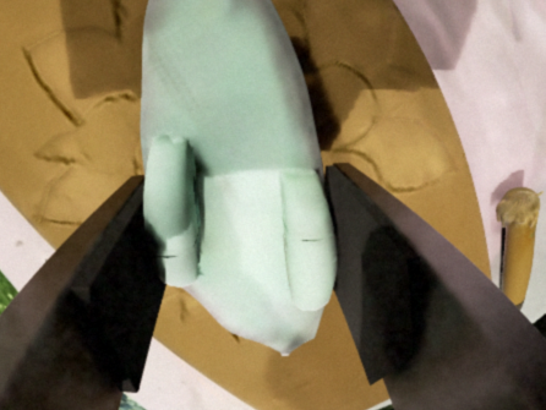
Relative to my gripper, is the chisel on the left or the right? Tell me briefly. Right, I think.
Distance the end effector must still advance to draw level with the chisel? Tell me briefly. 3.6 centimeters in the pointing direction.
